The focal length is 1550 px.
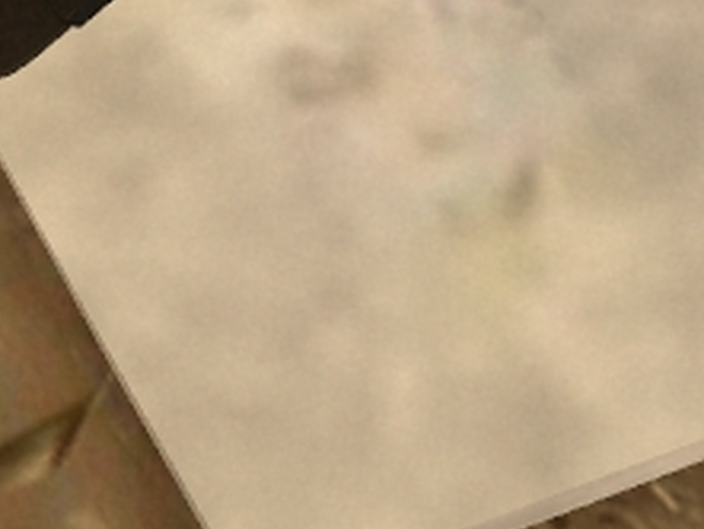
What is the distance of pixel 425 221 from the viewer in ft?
1.186

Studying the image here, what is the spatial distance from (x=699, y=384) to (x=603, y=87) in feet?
0.254

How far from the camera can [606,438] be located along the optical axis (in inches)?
13.48

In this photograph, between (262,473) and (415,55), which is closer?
(262,473)

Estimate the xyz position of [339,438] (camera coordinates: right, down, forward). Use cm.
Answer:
(-0.3, 3.8, 34.1)

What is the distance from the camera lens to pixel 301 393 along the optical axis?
345 millimetres

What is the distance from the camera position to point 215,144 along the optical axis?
0.368 m

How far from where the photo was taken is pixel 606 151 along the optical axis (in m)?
0.369

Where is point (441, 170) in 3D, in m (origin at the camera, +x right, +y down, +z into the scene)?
(0.021, -0.022, 0.366)

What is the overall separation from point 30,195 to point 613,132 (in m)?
0.138

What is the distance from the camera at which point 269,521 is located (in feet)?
1.096

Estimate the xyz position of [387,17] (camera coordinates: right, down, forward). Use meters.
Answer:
(0.009, -0.061, 0.382)

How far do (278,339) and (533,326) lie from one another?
5.8 centimetres

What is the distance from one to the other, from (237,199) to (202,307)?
0.092 feet

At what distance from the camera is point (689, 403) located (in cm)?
34.6

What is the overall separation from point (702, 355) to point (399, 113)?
0.300 feet

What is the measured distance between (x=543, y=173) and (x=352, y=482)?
8.8 cm

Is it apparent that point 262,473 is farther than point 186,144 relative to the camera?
No

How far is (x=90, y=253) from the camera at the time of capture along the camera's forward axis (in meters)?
0.356

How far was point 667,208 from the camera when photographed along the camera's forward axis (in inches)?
14.32

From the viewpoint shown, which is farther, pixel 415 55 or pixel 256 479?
pixel 415 55
